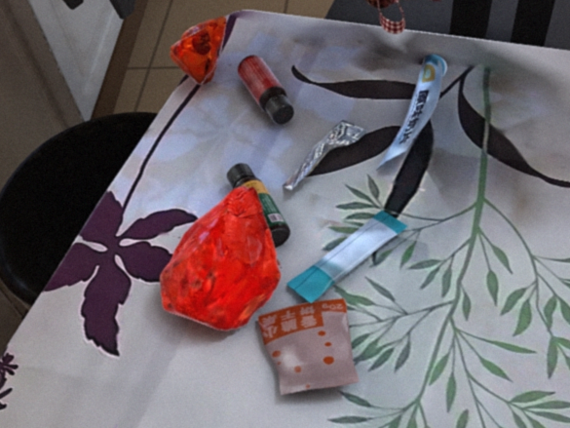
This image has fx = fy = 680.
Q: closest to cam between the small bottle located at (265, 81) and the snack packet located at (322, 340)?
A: The snack packet is in front.
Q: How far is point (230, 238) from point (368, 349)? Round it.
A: About 11 centimetres apart.
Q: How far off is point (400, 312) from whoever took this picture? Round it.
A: I'd say 45 centimetres.
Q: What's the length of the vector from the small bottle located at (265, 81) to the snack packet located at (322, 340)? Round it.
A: My estimate is 24 centimetres.
